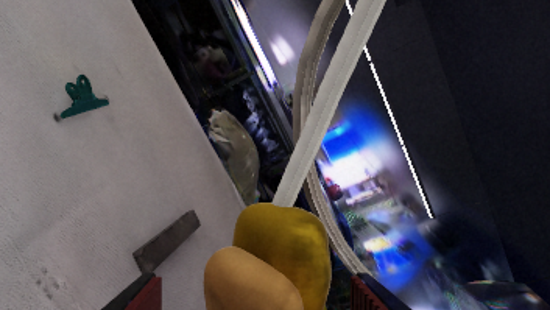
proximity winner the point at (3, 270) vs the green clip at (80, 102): The point at (3, 270).
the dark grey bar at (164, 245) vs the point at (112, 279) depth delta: 0.120 meters.
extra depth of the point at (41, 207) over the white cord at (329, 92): 0.283 meters.
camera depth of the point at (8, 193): 0.357 meters.
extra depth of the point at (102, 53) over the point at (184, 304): 0.089 meters.
